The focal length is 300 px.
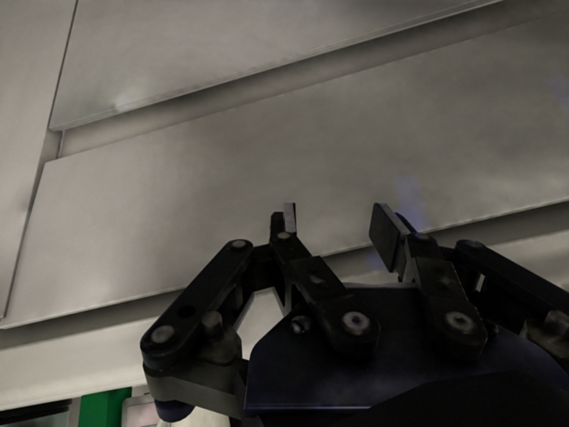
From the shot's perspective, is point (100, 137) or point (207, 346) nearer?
point (207, 346)

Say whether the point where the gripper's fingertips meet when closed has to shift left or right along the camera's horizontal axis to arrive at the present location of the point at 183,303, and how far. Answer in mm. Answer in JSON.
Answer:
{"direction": "left", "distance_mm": 57}

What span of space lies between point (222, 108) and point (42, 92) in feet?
0.765

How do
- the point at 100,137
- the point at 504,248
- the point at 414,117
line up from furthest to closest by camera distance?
the point at 100,137
the point at 414,117
the point at 504,248

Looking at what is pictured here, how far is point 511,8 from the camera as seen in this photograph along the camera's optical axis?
30.0 cm

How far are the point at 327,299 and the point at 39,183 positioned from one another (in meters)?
0.348

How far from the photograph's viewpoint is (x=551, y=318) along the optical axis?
0.087m

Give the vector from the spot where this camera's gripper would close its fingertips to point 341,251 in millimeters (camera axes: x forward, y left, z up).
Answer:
(47, -14, -25)

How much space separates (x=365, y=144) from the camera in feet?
0.817

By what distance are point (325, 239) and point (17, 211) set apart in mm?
300

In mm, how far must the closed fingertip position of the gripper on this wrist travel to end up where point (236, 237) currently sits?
94

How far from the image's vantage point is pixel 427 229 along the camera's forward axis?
21.1 cm

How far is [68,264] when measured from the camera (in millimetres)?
259

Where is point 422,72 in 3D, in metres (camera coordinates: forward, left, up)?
(0.267, -0.122, 0.125)

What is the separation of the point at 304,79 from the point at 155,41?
192mm

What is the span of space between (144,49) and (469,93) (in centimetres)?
35.1

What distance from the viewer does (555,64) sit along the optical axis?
24.4 cm

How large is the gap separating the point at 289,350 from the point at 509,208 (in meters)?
0.205

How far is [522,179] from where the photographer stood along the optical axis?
0.212 metres

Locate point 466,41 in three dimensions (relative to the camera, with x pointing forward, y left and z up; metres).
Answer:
(0.271, -0.164, 0.154)

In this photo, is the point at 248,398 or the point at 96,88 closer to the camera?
the point at 248,398

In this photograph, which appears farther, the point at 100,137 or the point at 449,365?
the point at 100,137

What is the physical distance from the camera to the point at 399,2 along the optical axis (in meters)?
0.305

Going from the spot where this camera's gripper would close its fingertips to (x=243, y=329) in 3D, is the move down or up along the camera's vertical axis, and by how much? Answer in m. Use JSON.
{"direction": "down", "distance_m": 0.075}

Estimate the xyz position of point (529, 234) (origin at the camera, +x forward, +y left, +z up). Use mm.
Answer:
(213, -174, -15)

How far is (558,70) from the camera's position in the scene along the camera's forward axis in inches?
9.49

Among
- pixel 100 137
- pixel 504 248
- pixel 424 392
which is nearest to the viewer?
pixel 424 392
